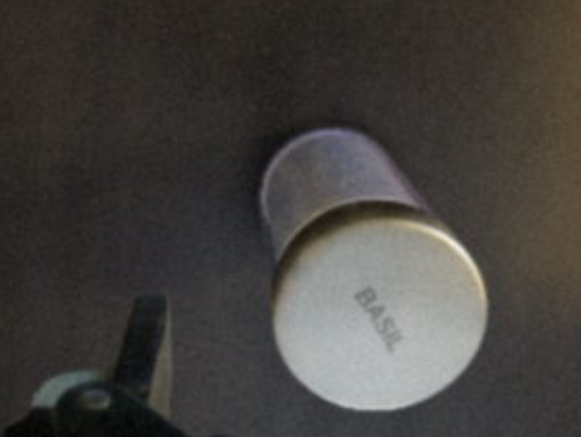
For the arm to point straight at the clear jar located at (327, 155), its up/down shift in the gripper's own frame is 2.2 cm up.
For the fingers to line up with the clear jar located at (327, 155), the hand should shift 0.5 cm left.
The distance from the fingertips to the spot at (103, 210) is 11.1 cm.
Along the tool axis, the clear jar located at (327, 155) sits beyond the tool tip by 4.7 cm.
